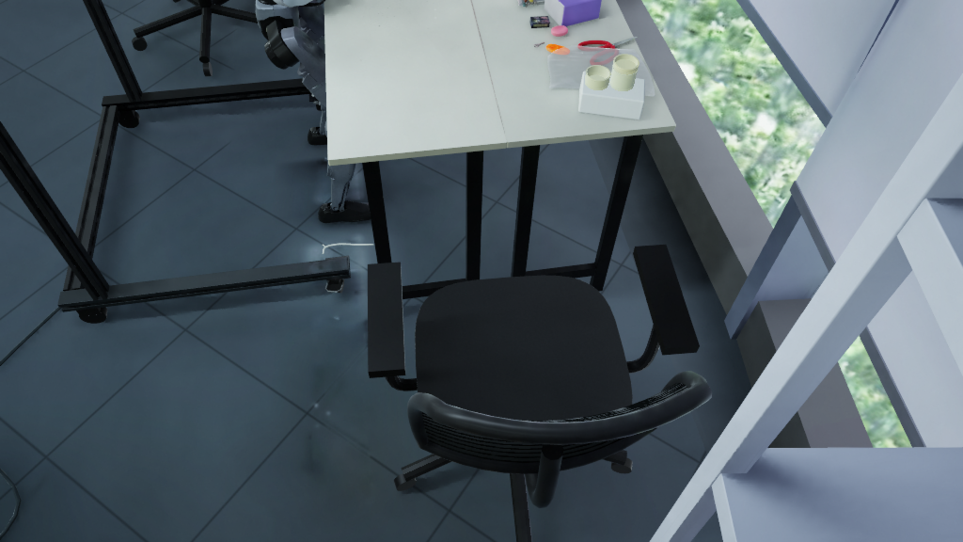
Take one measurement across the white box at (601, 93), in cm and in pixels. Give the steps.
Physical size ≈ 15.1 cm
Endpoints: (579, 91), (644, 99)
Size in pixels = √((644 − 579)² + (99 − 91)²) = 65 px
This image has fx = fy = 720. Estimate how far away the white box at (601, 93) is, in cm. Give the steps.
Depth = focal length × physical size / size in pixels = 720 × 15.1 / 65 = 167.3 cm
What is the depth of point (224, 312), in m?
2.280
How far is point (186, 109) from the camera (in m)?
2.855
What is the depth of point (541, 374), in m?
1.624
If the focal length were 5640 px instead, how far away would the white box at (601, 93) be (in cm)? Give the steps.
Depth = focal length × physical size / size in pixels = 5640 × 15.1 / 65 = 1310.2 cm
